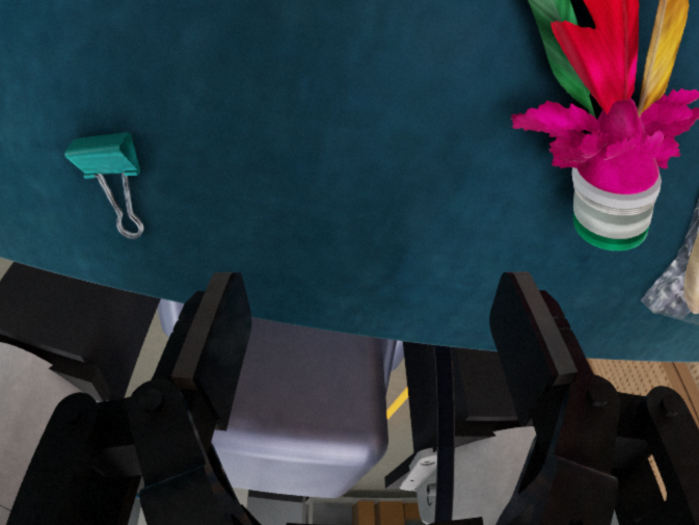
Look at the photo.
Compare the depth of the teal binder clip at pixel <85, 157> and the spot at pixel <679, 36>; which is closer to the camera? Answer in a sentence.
Depth-wise, of the teal binder clip at pixel <85, 157> and the spot at pixel <679, 36>, the nearer is the spot at pixel <679, 36>.

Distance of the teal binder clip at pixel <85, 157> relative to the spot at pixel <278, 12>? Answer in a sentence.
The distance separating the spot at pixel <278, 12> and the teal binder clip at pixel <85, 157> is roughly 10.3 cm.

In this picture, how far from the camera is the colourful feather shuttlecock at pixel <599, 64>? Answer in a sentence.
The colourful feather shuttlecock at pixel <599, 64> lies at roughly 10.4 cm from the camera.

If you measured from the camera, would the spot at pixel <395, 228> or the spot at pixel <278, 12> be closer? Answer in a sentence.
For the spot at pixel <395, 228> versus the spot at pixel <278, 12>, closer to the camera is the spot at pixel <278, 12>.

